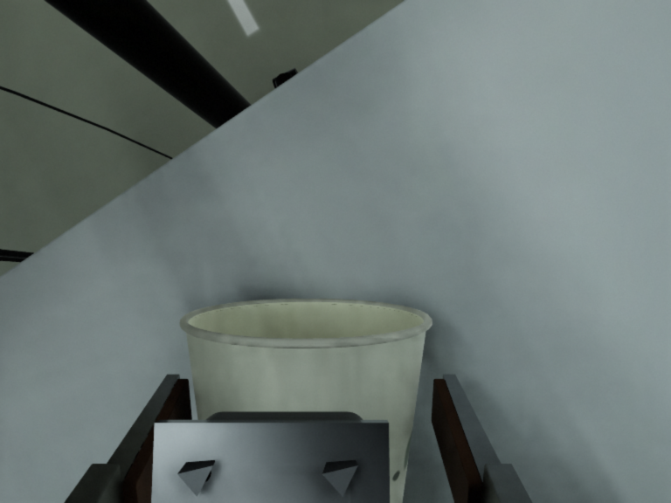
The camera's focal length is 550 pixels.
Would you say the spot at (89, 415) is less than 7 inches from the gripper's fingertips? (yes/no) Yes
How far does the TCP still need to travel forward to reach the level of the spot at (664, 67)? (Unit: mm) ~48 millimetres
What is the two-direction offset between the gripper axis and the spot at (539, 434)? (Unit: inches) 3.0 inches to the right and 0.8 inches down
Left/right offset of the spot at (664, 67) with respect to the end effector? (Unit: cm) 11.8 centimetres to the right
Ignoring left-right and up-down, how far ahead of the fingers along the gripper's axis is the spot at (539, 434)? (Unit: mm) ~11 millimetres
